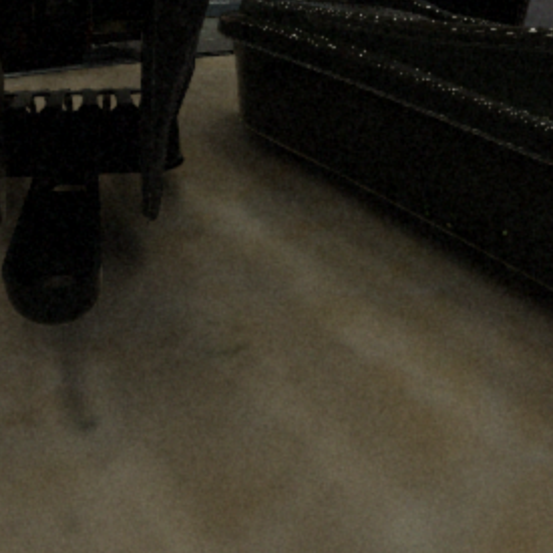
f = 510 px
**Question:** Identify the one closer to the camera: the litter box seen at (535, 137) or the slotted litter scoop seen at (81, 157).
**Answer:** That's the litter box.

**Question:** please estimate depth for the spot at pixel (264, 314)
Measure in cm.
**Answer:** It's about 16.5 cm away.

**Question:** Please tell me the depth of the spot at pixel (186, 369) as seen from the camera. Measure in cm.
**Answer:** Its depth is about 14.1 cm.

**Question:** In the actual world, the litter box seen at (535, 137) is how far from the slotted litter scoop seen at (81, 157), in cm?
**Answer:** 17.1 cm

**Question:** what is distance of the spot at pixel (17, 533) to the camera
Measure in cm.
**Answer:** Roughly 9.1 cm.

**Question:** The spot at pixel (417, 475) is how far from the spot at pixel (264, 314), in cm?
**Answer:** roughly 7.1 cm

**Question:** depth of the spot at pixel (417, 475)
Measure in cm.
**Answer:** 12.2 cm from the camera.

